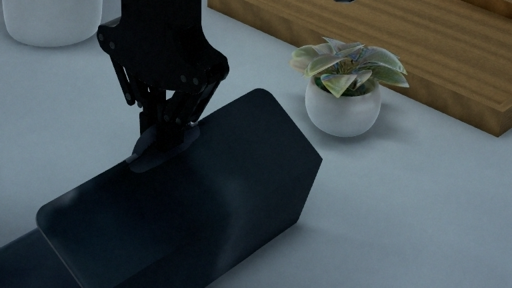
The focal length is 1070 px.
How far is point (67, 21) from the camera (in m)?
0.985
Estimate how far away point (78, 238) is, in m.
0.620
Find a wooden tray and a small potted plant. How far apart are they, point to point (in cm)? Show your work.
Wooden tray: pixel (490, 119), depth ≈ 89.7 cm
Small potted plant: pixel (345, 98), depth ≈ 86.0 cm
Difference in the image plane ≈ 12.6 cm
Depth difference = 89.7 - 86.0 = 3.7 cm
Straight-line distance = √(difference in the image plane² + depth difference²) = √(12.6² + 3.7²) = 13.1 cm
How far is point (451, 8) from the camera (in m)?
1.089
